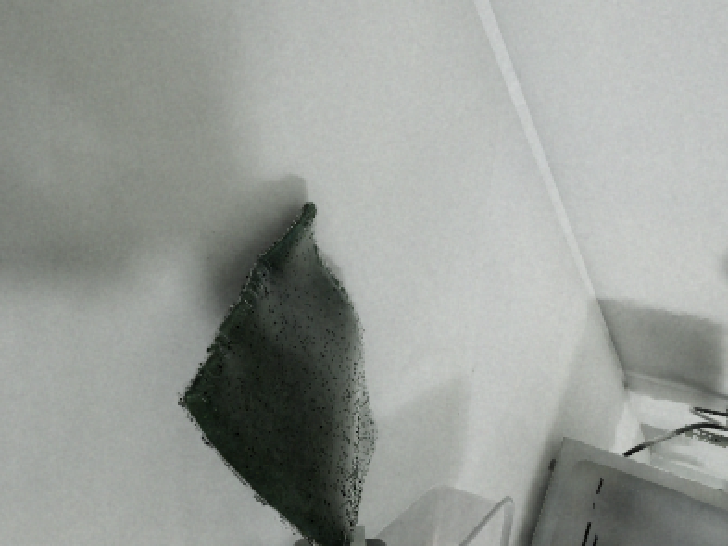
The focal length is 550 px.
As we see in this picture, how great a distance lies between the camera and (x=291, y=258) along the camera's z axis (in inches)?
8.18

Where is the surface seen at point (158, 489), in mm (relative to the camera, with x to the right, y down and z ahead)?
(-74, 78, 196)

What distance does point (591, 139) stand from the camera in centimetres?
40.1

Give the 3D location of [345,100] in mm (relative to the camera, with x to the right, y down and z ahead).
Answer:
(-8, -74, 241)

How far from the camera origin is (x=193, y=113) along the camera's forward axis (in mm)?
180

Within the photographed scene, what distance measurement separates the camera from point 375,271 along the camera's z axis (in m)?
0.284

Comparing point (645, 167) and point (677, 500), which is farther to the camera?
point (677, 500)

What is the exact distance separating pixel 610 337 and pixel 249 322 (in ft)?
2.525

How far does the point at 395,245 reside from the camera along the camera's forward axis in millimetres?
296

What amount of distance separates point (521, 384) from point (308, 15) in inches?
16.12

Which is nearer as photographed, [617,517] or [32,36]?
[32,36]

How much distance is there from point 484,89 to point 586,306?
1.362 feet

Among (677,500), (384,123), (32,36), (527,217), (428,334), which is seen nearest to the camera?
(32,36)

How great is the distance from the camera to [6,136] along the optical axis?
13.8 cm

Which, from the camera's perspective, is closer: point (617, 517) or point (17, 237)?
point (17, 237)

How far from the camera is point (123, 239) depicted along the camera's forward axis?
0.551ft

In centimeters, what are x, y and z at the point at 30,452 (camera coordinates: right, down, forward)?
(-9.6, 5.2, 15.6)

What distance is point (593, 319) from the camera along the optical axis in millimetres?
726

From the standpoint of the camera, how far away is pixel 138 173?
0.551 ft

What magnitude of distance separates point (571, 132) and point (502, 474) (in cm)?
32.5

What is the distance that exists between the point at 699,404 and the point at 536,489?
1.704 ft

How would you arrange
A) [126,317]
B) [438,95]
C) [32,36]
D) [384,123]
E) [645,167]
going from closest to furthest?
1. [32,36]
2. [126,317]
3. [384,123]
4. [438,95]
5. [645,167]
